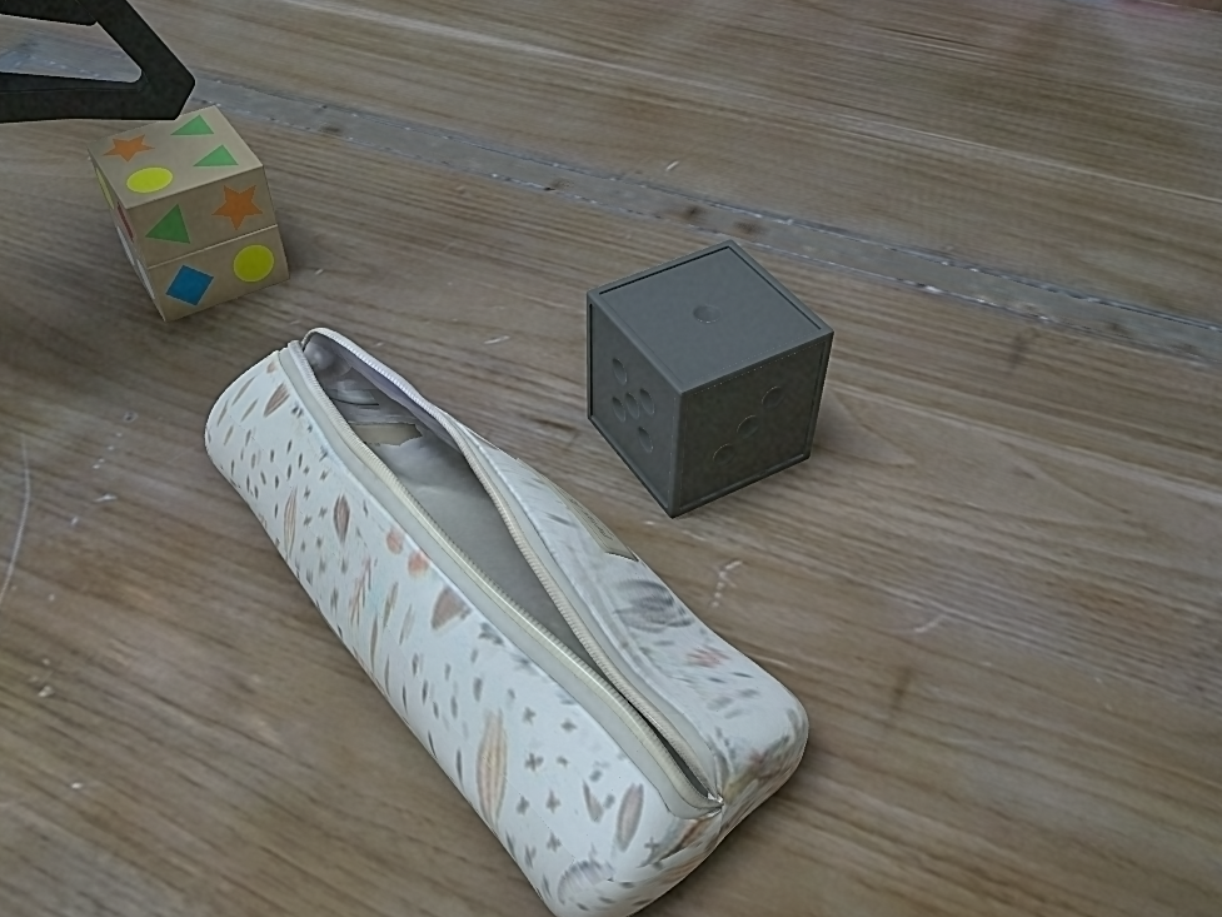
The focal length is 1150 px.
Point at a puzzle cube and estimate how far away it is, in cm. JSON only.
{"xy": [191, 258], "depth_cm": 41.8}
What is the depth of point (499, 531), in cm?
35.7
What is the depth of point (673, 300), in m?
0.349
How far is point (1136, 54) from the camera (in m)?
0.549
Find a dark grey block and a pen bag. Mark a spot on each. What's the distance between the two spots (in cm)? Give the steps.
Dark grey block: at (671, 388), depth ≈ 32.4 cm
Pen bag: at (342, 453), depth ≈ 31.9 cm
Difference across the image ≈ 9.3 cm
Depth difference = 32.4 − 31.9 = 0.5 cm
Straight-line distance = √(difference across the image² + depth difference²) = √(9.3² + 0.5²) = 9.3 cm
